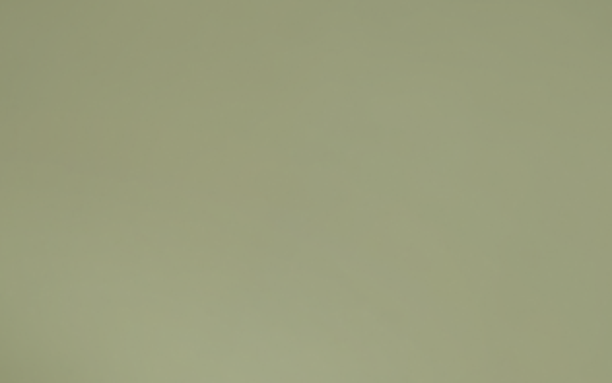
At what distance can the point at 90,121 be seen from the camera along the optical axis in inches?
23.84

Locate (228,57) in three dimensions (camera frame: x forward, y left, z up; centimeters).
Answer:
(62.2, 1.4, 2.3)

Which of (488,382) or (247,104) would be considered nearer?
(488,382)

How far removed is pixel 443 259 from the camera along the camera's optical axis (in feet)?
1.86

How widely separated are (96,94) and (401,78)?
52mm

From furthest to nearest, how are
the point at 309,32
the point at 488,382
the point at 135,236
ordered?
the point at 309,32, the point at 135,236, the point at 488,382

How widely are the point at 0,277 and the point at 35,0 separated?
0.09 m

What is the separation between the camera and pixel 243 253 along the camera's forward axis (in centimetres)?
57.1

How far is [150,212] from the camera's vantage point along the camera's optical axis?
22.90 inches

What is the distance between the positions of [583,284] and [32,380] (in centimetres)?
8.8

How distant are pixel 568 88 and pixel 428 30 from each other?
0.102 ft

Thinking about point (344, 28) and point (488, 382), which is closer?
point (488, 382)

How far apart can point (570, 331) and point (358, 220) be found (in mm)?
45

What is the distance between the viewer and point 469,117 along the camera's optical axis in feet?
1.98

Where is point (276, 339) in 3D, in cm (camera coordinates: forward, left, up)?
(55.1, 0.4, -2.3)

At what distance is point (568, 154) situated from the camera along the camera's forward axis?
594mm

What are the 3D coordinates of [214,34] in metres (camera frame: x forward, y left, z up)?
(0.629, 0.016, 0.028)

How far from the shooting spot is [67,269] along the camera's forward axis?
56.8 centimetres

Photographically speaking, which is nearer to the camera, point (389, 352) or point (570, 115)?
point (389, 352)

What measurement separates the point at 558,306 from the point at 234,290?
0.167 feet

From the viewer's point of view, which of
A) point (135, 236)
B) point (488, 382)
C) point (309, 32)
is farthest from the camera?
point (309, 32)

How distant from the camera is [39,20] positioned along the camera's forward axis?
2.081ft

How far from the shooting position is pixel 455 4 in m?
0.64
